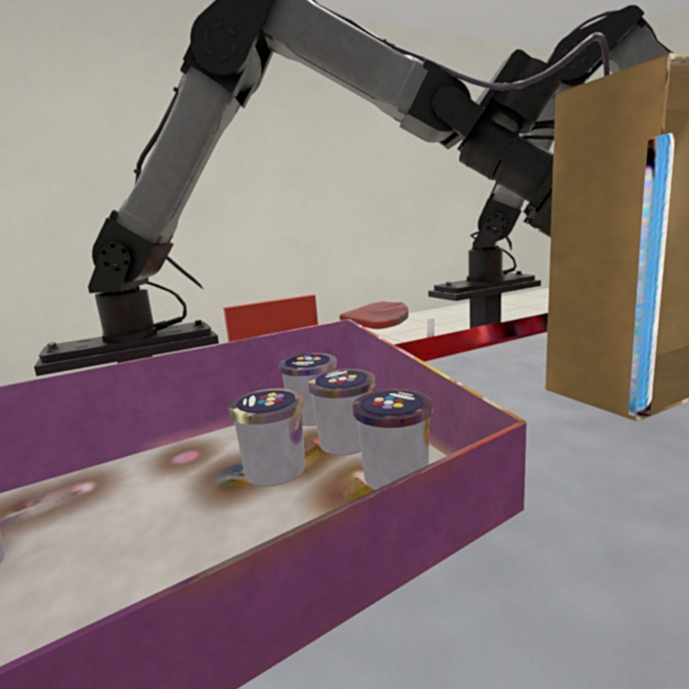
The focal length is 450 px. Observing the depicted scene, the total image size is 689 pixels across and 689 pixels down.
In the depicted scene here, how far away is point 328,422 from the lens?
0.306m

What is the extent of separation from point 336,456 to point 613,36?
746 mm

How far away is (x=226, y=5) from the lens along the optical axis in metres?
0.460

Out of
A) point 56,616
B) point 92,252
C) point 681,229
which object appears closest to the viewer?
point 56,616

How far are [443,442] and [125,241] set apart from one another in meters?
0.439

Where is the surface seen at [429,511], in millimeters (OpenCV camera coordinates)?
(38, 75, 199)

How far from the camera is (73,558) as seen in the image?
0.752 feet

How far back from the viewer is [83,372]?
1.021ft

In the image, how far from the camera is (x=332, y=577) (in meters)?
0.175

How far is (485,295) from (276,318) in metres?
0.684

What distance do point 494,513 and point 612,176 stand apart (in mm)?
248

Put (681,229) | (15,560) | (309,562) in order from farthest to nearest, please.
(681,229) → (15,560) → (309,562)

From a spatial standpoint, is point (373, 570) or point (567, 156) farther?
point (567, 156)

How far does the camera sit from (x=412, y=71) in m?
0.491

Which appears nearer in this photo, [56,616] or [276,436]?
[56,616]

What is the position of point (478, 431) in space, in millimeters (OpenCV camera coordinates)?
(79, 51, 263)

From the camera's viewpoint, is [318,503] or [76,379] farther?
[76,379]

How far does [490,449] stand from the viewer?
0.216m

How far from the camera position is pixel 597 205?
1.072 feet

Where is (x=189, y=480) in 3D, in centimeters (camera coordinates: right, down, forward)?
(-10.3, 9.0, 29.5)

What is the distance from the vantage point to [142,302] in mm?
567

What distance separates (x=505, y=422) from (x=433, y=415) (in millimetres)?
69

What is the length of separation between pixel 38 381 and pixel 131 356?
26.7cm
